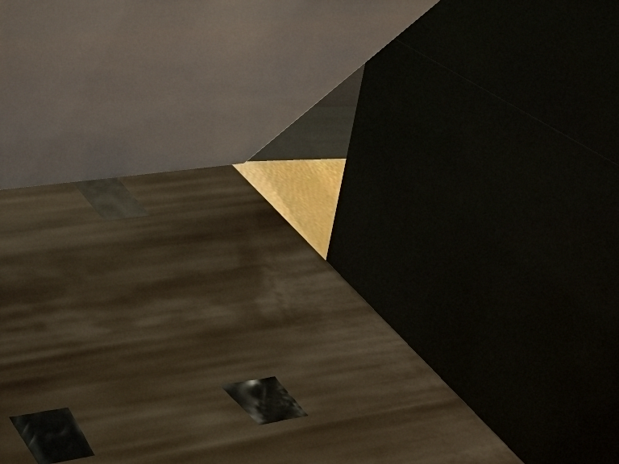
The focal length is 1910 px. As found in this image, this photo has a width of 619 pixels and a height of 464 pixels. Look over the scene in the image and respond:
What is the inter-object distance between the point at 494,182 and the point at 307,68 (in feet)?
0.53

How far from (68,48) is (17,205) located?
9.8 centimetres

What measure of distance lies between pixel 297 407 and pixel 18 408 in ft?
0.20

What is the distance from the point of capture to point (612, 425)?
1.851 ft

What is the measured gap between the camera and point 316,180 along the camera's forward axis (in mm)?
936

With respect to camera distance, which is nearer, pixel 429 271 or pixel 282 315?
pixel 282 315

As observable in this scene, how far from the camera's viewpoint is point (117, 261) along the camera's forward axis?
17.75 inches

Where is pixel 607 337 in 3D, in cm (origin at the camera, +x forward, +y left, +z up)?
(55.8, -8.7, -3.1)

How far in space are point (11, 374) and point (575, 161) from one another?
0.689 feet

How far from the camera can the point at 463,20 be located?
1.872ft

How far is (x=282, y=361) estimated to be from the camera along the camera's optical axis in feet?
1.40

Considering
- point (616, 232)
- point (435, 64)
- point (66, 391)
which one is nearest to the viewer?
point (66, 391)

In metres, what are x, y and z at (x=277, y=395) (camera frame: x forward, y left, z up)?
(0.413, 0.007, -0.035)

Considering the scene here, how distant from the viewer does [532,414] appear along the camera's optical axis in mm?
587

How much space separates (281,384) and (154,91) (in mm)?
70

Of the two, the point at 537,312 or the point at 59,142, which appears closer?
the point at 59,142

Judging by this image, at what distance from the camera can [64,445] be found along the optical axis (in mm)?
384

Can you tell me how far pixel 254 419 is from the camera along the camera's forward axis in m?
0.40

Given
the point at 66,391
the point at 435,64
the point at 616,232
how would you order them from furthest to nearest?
the point at 435,64 → the point at 616,232 → the point at 66,391

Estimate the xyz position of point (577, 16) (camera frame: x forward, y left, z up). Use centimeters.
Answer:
(53.9, -7.6, 6.1)

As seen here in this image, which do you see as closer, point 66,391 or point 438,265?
point 66,391

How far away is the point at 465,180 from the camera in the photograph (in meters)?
0.58

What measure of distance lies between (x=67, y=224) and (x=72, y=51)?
3.58 inches
